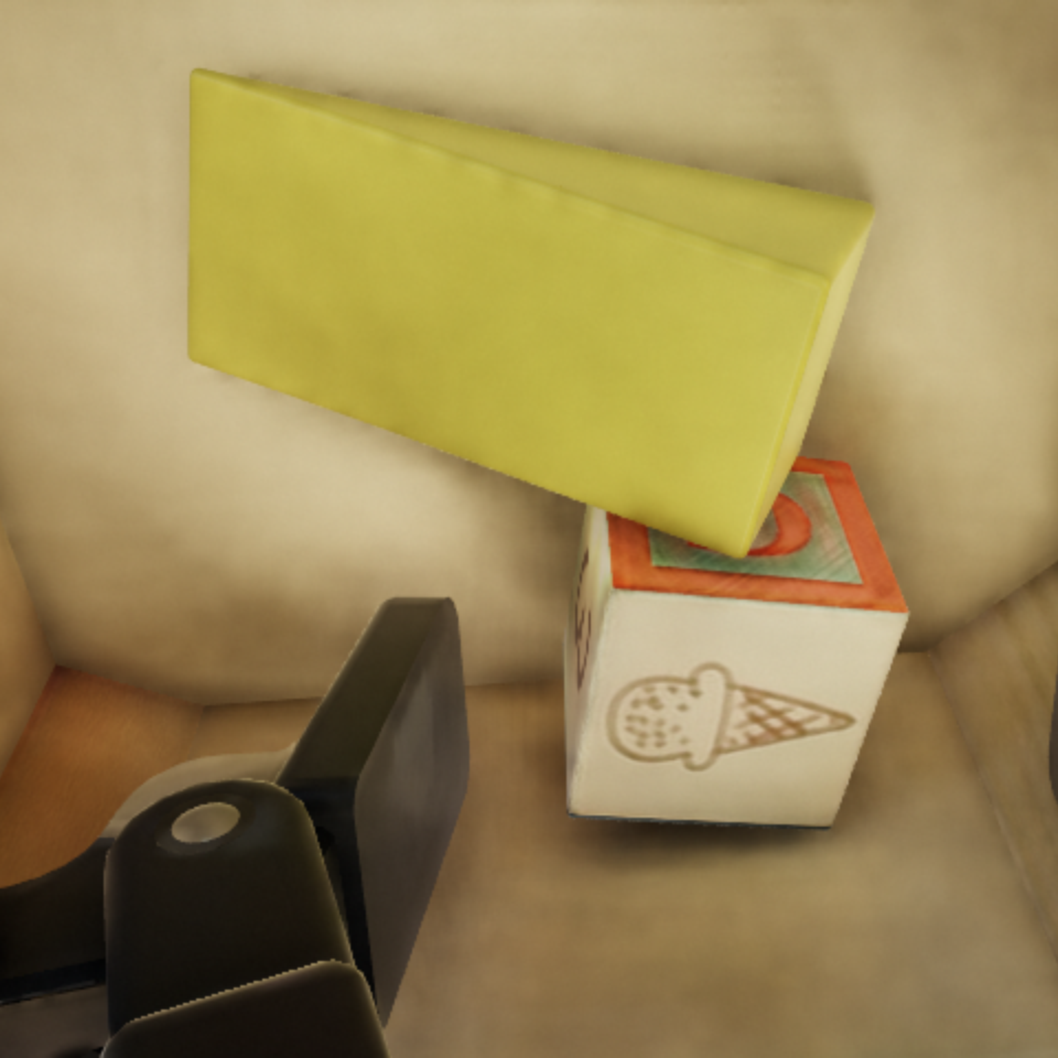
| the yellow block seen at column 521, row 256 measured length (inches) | 2.4 |
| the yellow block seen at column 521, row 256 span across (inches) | 1.2 |
